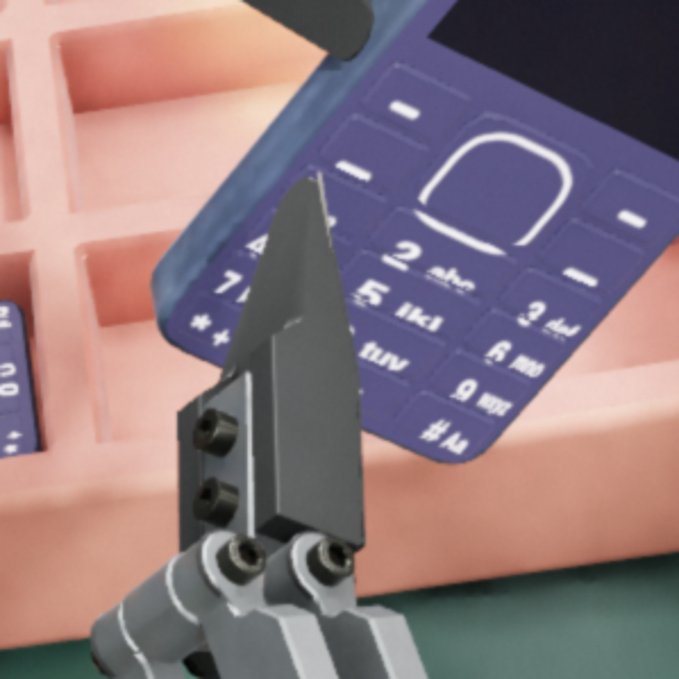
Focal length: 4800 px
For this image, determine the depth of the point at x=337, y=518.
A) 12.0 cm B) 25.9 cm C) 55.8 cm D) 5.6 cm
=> C)
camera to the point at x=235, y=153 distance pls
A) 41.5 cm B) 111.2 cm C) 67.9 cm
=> B)
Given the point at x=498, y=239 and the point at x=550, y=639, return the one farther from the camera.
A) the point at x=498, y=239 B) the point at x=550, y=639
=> B)
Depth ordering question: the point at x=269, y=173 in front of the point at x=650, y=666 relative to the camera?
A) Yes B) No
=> A)
